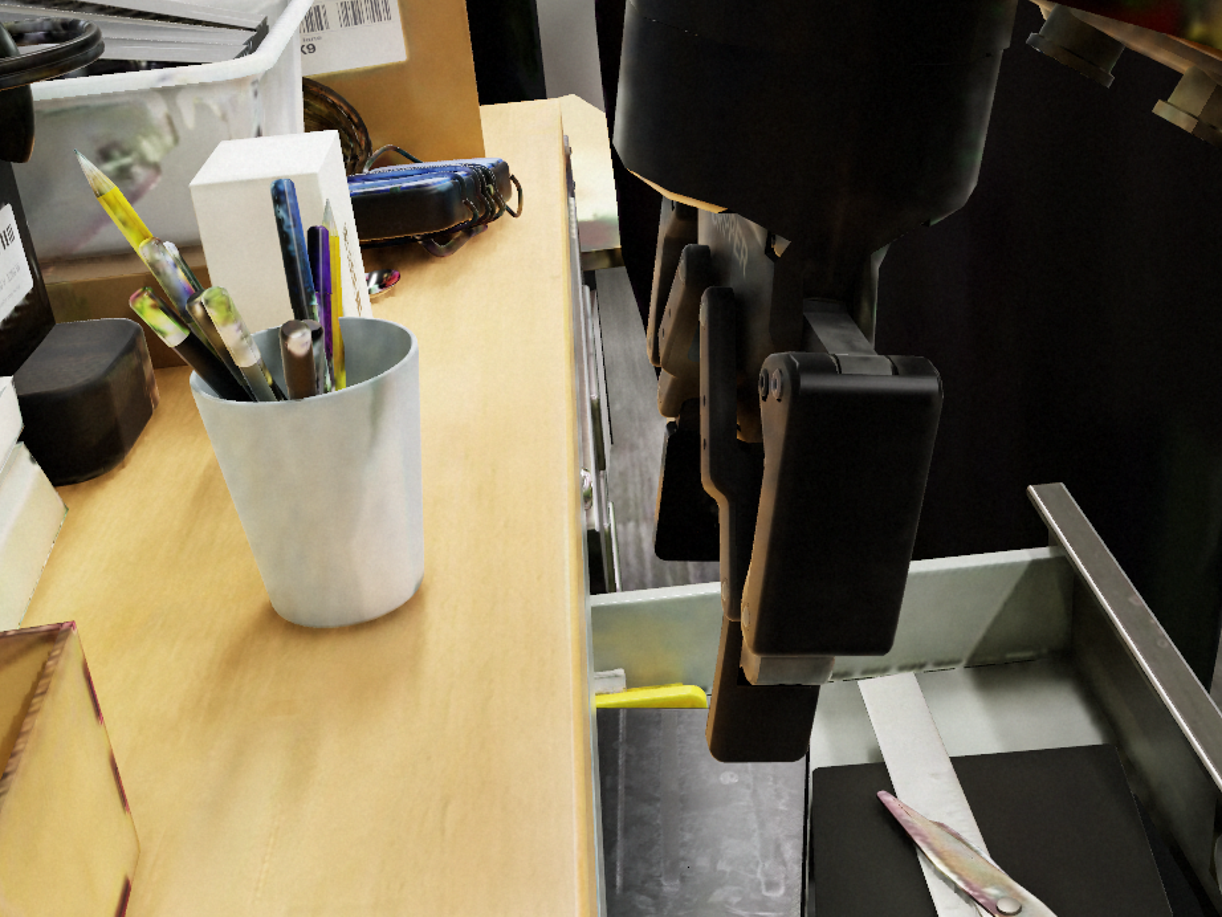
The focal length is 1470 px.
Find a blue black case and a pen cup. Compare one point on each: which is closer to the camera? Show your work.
Blue black case: pixel (457, 187), depth ≈ 85.8 cm
Pen cup: pixel (304, 532), depth ≈ 49.8 cm
Depths: 49.8 < 85.8
Answer: pen cup
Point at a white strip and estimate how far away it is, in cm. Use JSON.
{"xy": [937, 790], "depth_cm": 59.5}
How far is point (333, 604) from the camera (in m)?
0.514
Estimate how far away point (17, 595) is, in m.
0.550
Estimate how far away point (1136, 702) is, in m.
0.634
